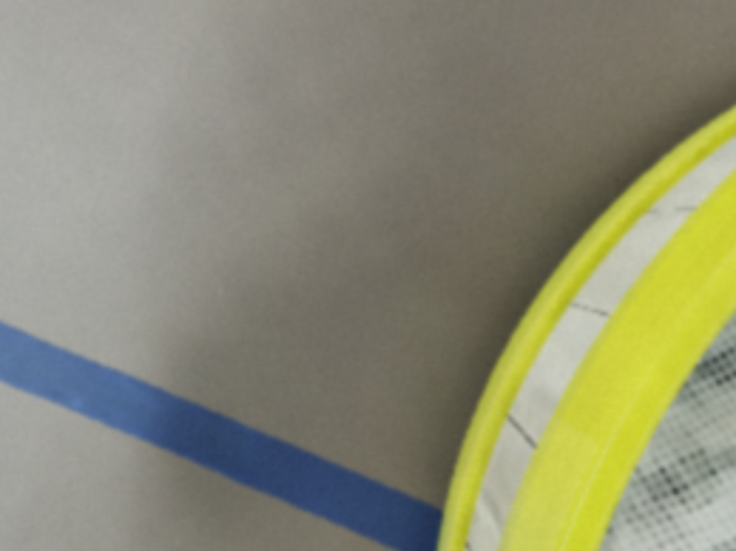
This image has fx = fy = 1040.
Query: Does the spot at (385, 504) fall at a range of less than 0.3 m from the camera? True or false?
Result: True
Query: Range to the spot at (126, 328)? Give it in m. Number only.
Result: 0.185
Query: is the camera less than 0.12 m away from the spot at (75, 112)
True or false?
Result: False
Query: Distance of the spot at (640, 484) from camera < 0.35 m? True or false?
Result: True
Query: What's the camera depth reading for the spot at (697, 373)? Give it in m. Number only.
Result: 0.159
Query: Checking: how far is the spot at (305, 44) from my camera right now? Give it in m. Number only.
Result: 0.183
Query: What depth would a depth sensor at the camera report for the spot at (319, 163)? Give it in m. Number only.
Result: 0.184
